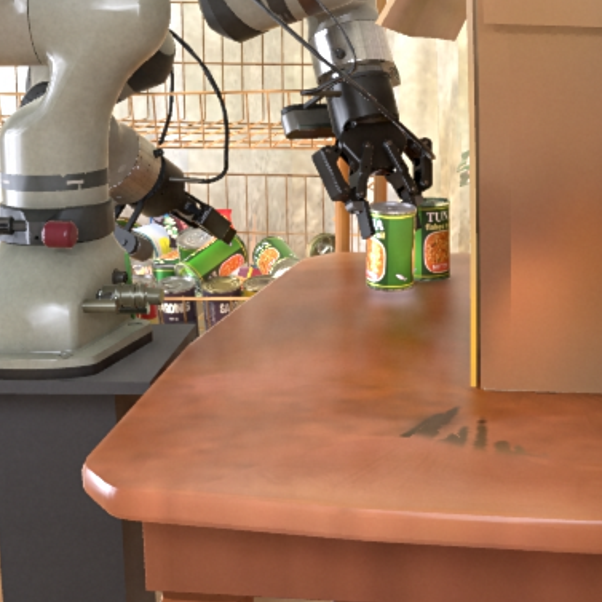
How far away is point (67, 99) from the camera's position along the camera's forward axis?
1.465m

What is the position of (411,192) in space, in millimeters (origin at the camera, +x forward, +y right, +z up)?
(1605, 120, 119)

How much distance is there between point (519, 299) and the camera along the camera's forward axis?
120.0cm

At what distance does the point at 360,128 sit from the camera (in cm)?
159.9

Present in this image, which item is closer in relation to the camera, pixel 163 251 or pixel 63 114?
pixel 63 114

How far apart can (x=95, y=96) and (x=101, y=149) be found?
0.060m

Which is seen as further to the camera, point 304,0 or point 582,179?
point 304,0

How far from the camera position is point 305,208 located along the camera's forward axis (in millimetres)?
2232

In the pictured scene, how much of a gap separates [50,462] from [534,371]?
53.8 centimetres

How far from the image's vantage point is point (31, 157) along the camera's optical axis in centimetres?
148.0

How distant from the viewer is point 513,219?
1.185 metres

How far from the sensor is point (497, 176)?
1181 millimetres

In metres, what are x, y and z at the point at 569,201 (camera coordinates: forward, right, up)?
(1.170, 0.214, 0.079)

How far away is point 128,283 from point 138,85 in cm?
28.4

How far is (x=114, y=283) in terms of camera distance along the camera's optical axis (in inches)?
59.98

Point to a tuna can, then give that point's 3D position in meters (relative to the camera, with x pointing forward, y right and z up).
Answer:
[396, 238], at (1.573, 0.103, 0.067)

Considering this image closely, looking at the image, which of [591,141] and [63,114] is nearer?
[591,141]

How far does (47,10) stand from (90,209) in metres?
0.203
